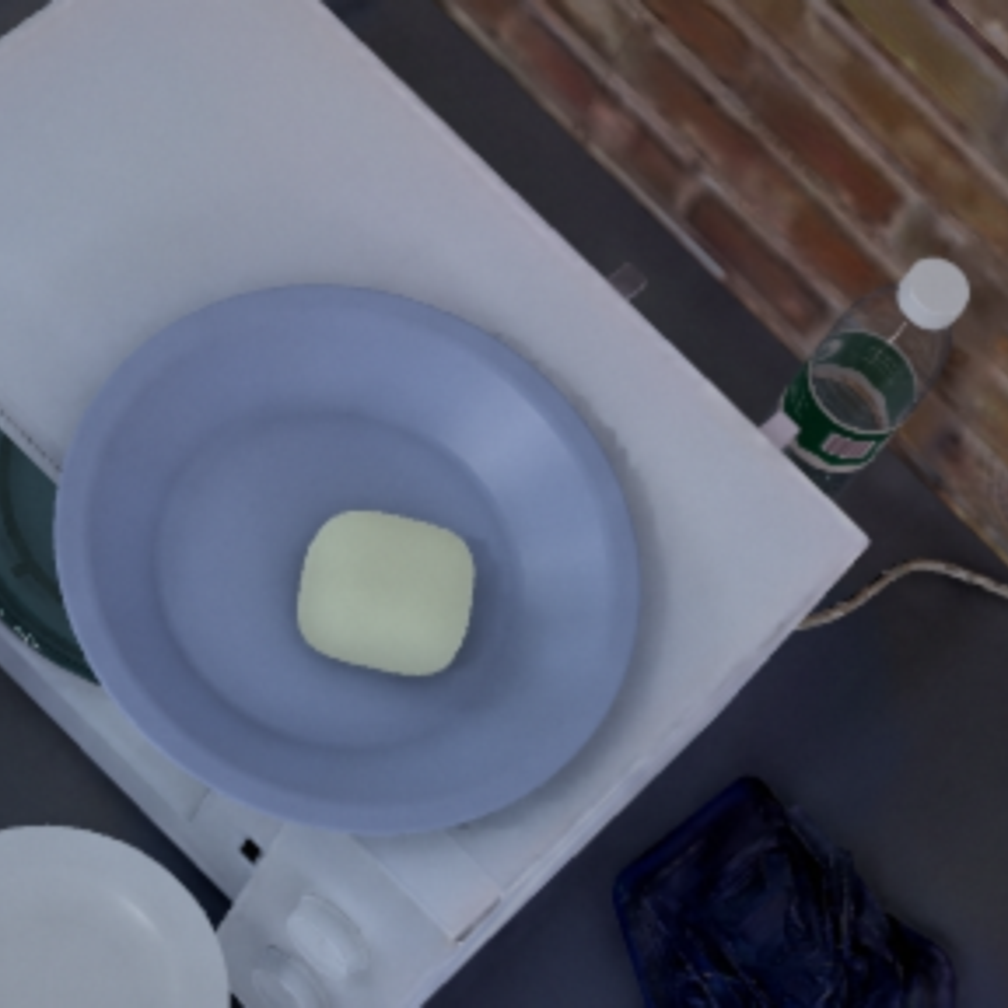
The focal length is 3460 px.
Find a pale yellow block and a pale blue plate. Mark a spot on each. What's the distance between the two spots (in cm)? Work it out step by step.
Pale yellow block: at (372, 600), depth ~ 152.1 cm
Pale blue plate: at (243, 477), depth ~ 157.0 cm
Difference in the image plane ~ 8.2 cm
Depth difference = 157.0 - 152.1 = 4.9 cm
Distance = sqrt(difference in the image plane**2 + depth difference**2) = sqrt(8.2**2 + 4.9**2) = 9.6 cm
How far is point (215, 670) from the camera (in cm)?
152.6
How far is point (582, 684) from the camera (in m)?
1.550
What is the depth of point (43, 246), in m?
1.592
